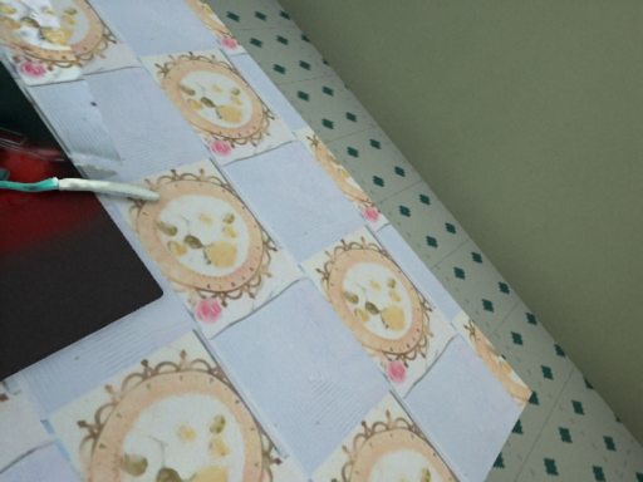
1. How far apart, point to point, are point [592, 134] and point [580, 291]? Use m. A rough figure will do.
0.6 m.
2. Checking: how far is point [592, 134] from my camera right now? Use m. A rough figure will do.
1.4 m.
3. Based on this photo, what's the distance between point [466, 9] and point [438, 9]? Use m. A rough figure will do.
0.1 m.
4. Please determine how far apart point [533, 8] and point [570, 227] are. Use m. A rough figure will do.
0.7 m.
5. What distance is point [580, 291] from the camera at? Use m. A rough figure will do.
1.6 m.
